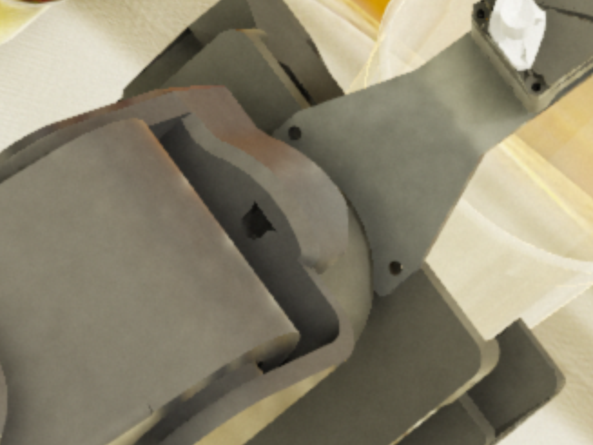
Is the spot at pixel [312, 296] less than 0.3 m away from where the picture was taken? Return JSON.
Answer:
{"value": false}
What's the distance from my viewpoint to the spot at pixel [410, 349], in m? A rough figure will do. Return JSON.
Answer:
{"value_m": 0.70}
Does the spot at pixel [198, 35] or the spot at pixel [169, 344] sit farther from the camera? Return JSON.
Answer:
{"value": "spot at pixel [198, 35]"}
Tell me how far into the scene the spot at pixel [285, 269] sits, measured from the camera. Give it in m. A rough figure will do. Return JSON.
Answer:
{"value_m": 0.66}
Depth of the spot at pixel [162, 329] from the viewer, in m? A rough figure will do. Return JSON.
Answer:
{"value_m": 0.61}
